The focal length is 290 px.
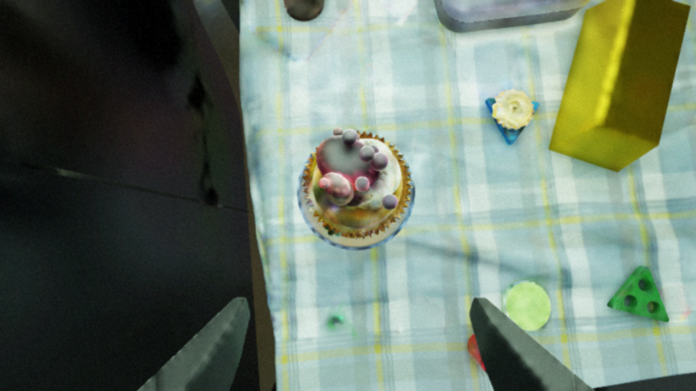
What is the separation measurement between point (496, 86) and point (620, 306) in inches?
9.62

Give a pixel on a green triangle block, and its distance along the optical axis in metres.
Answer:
[618,300], 0.273 metres

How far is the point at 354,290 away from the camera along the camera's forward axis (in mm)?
281

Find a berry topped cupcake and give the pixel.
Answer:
[358, 192]

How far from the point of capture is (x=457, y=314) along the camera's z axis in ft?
0.91

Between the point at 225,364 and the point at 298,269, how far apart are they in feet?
0.63

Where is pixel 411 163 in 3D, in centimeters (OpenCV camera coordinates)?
(6.5, -3.3, 29.4)

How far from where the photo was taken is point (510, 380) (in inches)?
3.44

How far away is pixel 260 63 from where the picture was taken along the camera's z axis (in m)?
0.31

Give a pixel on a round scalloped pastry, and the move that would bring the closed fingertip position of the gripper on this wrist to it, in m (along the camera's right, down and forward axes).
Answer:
(509,109), offset (0.157, -0.130, 0.175)

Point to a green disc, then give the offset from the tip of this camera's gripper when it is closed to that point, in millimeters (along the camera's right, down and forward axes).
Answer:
(531, 316), offset (170, 71, 161)

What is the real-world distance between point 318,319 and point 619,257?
0.30 meters

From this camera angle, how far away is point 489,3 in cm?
27.5

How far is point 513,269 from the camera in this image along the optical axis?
0.914 feet

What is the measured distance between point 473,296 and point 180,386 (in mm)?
269

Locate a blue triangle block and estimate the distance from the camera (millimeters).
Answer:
(507,138), 292 millimeters

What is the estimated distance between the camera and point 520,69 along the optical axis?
0.31 meters

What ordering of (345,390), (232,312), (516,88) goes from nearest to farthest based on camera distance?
(232,312), (345,390), (516,88)

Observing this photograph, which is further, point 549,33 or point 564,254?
point 549,33

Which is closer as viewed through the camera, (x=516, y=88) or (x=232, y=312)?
(x=232, y=312)

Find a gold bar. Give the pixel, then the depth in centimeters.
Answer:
(640, 43), 26.1 centimeters

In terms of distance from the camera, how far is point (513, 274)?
0.28 m

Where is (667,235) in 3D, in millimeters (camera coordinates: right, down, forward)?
(316, 40, 285)
